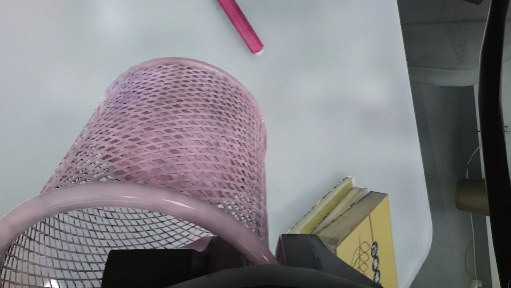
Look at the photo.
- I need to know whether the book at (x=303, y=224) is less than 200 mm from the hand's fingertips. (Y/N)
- N
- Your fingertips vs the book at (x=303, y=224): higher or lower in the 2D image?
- lower
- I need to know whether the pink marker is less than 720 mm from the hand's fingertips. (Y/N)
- Y
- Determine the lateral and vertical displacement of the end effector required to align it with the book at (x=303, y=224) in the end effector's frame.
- 54 mm to the right, 89 mm down
